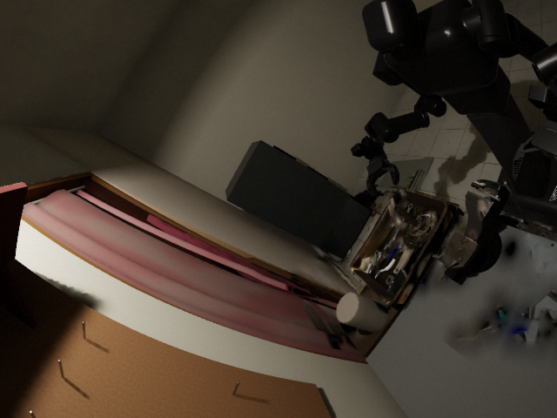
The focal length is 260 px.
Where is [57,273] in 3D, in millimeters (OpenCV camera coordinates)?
(-516, 149, 449)

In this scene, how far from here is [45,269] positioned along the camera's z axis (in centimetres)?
42.9

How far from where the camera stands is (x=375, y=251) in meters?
1.022

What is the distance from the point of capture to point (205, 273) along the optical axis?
3.346ft

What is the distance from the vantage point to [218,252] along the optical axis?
4.170ft

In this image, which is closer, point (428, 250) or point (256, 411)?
point (256, 411)

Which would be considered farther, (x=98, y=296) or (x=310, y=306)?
(x=310, y=306)

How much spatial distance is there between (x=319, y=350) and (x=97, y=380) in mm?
772

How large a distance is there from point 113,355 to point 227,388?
0.773 ft

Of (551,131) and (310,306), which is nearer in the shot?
(551,131)

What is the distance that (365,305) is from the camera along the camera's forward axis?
0.779 metres

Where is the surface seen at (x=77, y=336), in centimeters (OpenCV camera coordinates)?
(-36.2, 23.0, 33.9)

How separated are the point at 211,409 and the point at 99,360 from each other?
0.218 meters

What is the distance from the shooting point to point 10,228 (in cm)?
32.0

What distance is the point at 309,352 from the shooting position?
776 millimetres

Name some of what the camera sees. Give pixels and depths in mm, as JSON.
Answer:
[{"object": "off-white cylinder", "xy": [359, 315], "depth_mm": 759}, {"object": "dark pink cloth", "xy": [199, 244], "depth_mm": 1236}, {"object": "chainring crankset", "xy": [414, 231], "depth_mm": 840}, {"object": "brown rectangular tray", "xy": [405, 196], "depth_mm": 977}]

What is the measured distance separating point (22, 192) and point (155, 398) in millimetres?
450

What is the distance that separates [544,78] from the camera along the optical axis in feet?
0.980
